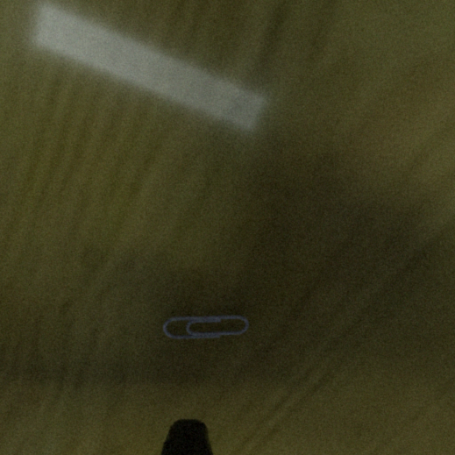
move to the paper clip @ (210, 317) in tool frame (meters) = 0.01 to the right, 0.01 up, 0.04 forward
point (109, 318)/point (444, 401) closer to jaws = point (109, 318)
